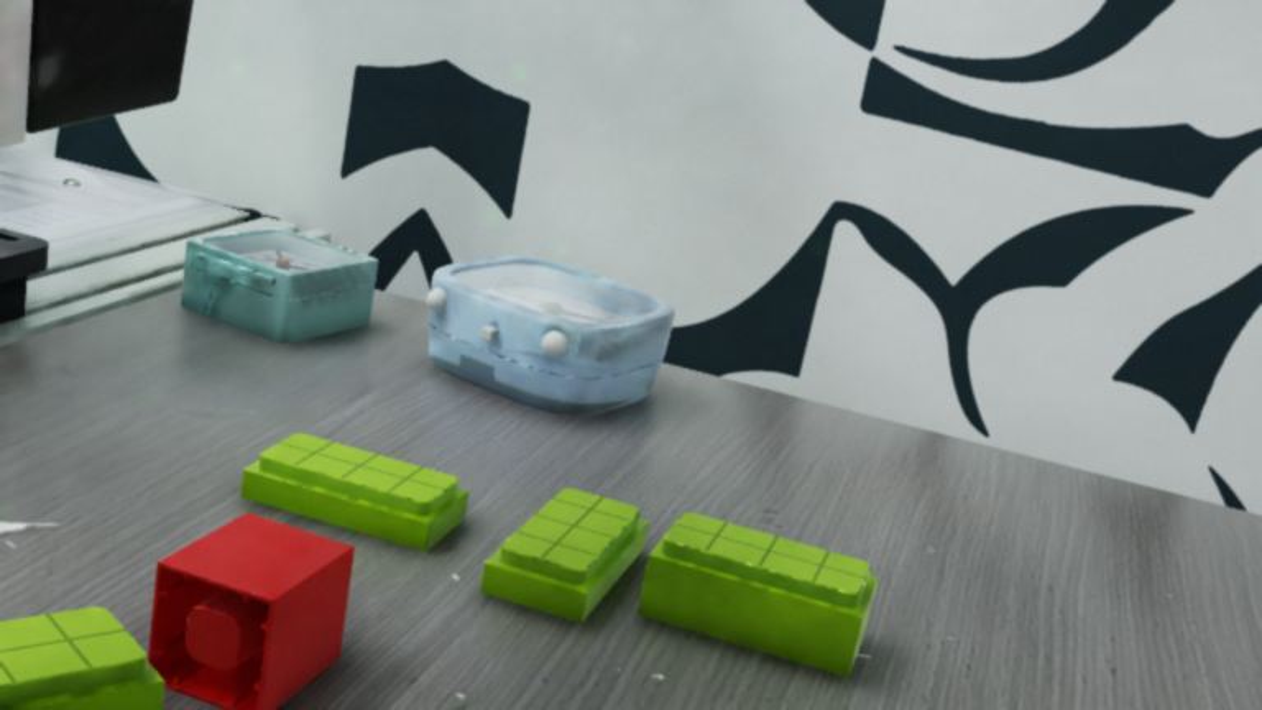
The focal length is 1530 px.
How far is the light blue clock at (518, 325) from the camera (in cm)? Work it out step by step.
Real size ≈ 10.2 cm
Opposite edges: (427, 295), (658, 372)
Size in pixels = √((658 - 427)² + (372 - 295)²) = 243 px
Distance = focal length × real size / size in pixels = 1530 × 10.2 / 243 = 64.2 cm
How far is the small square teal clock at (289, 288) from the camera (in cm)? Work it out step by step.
Real size ≈ 8.2 cm
Opposite edges: (185, 256), (371, 313)
Size in pixels = √((371 - 185)² + (313 - 256)²) = 195 px
Distance = focal length × real size / size in pixels = 1530 × 8.2 / 195 = 64.3 cm
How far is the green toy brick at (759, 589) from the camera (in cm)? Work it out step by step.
Real size ≈ 6.5 cm
Opposite edges: (649, 556), (867, 622)
Size in pixels = √((867 - 649)² + (622 - 556)²) = 228 px
Distance = focal length × real size / size in pixels = 1530 × 6.5 / 228 = 43.6 cm
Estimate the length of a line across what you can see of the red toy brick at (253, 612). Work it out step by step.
Real size ≈ 4.9 cm
Opposite edges: (154, 599), (343, 625)
Size in pixels = √((343 - 154)² + (625 - 599)²) = 191 px
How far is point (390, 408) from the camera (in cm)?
58.3
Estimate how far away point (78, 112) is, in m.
0.210
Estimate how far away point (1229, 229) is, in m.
0.695
